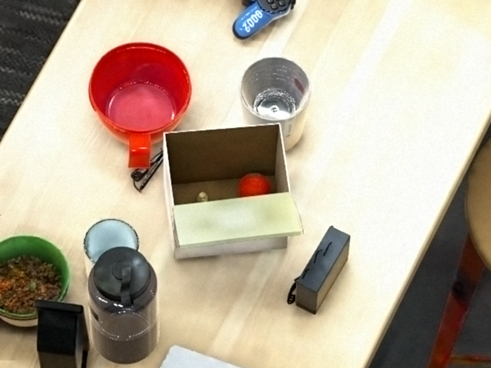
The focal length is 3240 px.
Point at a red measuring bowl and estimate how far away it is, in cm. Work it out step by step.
Location: (146, 73)
Edge pixels: (103, 124), (189, 73)
Size in pixels = √((189 - 103)² + (124 - 73)²) = 100 px
Physical size ≈ 13.7 cm
Depth = focal length · physical size / size in pixels = 3240 · 13.7 / 100 = 443.9 cm
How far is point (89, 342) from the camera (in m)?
4.323
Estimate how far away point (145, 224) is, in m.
4.395
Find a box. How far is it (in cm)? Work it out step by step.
Location: (231, 152)
Edge pixels: (165, 196), (288, 184)
Size in pixels = √((288 - 165)² + (196 - 184)²) = 124 px
Physical size ≈ 16.6 cm
Depth = focal length · physical size / size in pixels = 3240 · 16.6 / 124 = 433.7 cm
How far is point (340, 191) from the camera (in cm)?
443.2
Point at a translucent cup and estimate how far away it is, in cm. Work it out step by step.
Location: (266, 79)
Edge pixels: (240, 87), (310, 87)
Size in pixels = 310 - 240 = 70 px
Physical size ≈ 9.4 cm
Depth = focal length · physical size / size in pixels = 3240 · 9.4 / 70 = 435.1 cm
